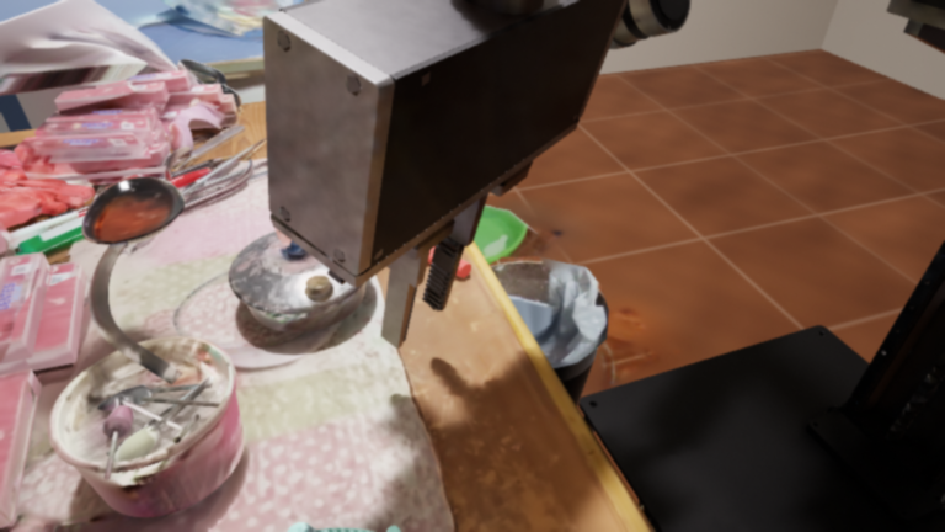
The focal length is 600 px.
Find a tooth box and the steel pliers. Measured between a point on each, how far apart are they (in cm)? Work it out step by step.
Tooth box: at (75, 126), depth ≈ 52.0 cm
Steel pliers: at (228, 189), depth ≈ 50.3 cm
Difference in the image plane ≈ 15.1 cm
Depth difference = 52.0 − 50.3 = 1.7 cm
Distance = √(difference in the image plane² + depth difference²) = √(15.1² + 1.7²) = 15.2 cm
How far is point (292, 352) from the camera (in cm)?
36.4
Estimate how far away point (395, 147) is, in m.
0.169
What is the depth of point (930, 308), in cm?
73.7
